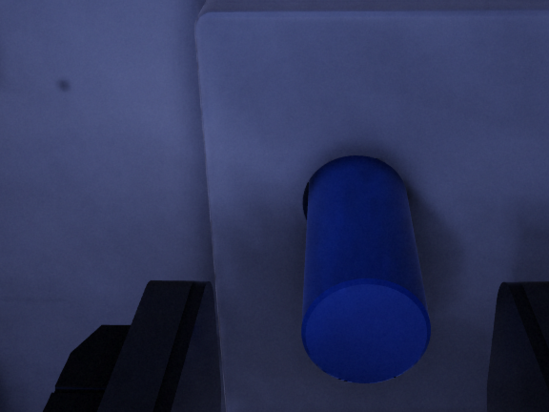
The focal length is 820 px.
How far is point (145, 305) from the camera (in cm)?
8.8
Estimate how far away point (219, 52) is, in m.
0.121
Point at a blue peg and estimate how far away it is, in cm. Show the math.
Position in the image: (355, 290)
Opposite edges: (304, 269), (420, 269)
Size in pixels = 420 − 304 = 116 px
True size ≈ 1.5 cm
Depth = focal length × true size / size in pixels = 820 × 1.5 / 116 = 10.6 cm
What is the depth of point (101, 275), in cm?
15.5
